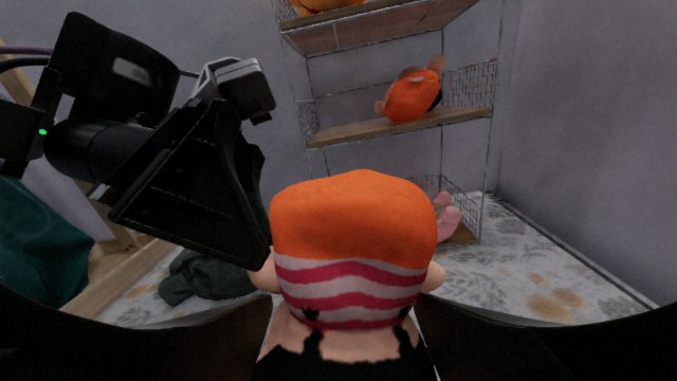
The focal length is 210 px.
1. Taking 7 centimetres as the threshold, is the spot at x=198, y=239 beyond it from the camera?
Yes
2. Camera-to-spot at x=121, y=249 range? Use cm. Roughly is fine. Write numbers in words.
Sixty-three centimetres
3. In terms of distance to the camera, which is greater: the stuffed doll at x=409, y=87 or the spot at x=515, y=238?
The spot at x=515, y=238
4. distance from camera to the spot at x=120, y=76? Use cm. Roughly is fine. Write numbers in words.
Seventeen centimetres
5. Between the spot at x=515, y=238 and the stuffed doll at x=409, y=87, what's the distance? Use cm. Roughly is fine. Write numbers in words.
Thirty-six centimetres
6. the spot at x=425, y=189 or the spot at x=326, y=143 nearer to camera
The spot at x=326, y=143
